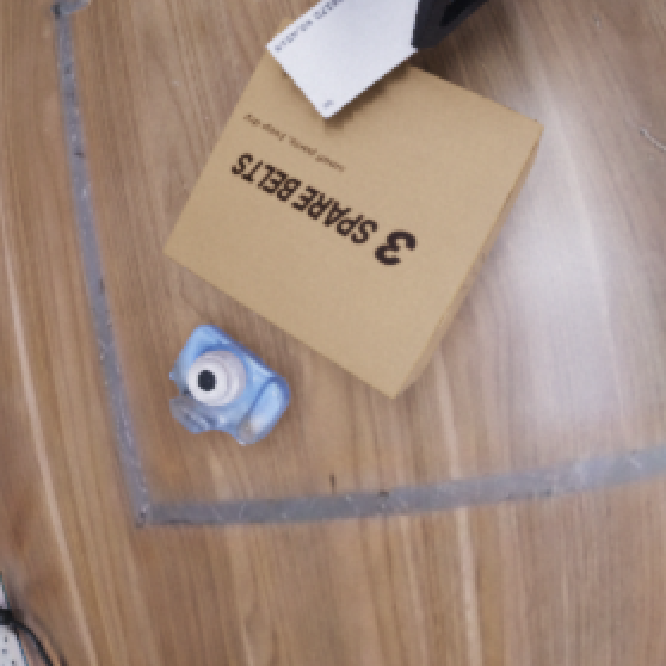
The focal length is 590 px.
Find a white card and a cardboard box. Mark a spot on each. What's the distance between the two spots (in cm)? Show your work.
White card: pixel (340, 51), depth ≈ 26.5 cm
Cardboard box: pixel (344, 247), depth ≈ 28.5 cm
Gap across the image ≈ 9.4 cm
Depth gap = 28.5 - 26.5 = 2.0 cm
Distance = sqrt(gap across the image^2 + depth gap^2) = sqrt(9.4^2 + 2.0^2) = 9.6 cm
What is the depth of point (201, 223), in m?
0.318
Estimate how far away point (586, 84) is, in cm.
30.9
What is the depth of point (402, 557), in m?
0.358
